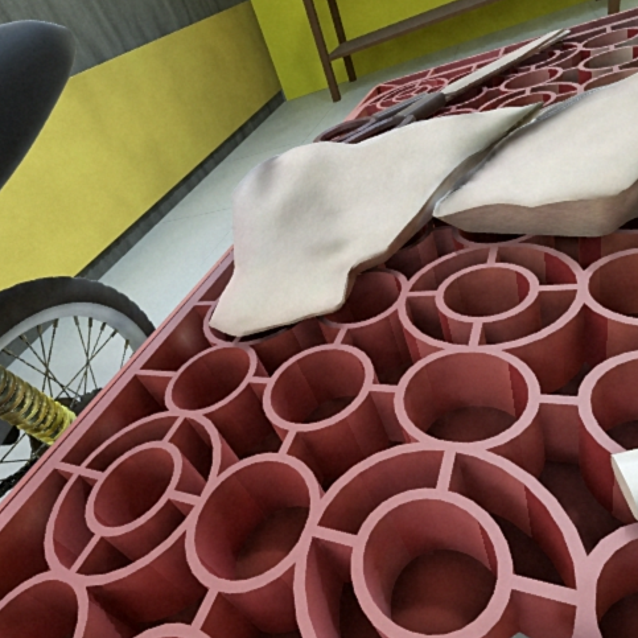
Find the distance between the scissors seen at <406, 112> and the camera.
239 mm
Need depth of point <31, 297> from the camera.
665 mm
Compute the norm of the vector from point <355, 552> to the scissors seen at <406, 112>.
223 mm
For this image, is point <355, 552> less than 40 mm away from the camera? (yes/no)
no
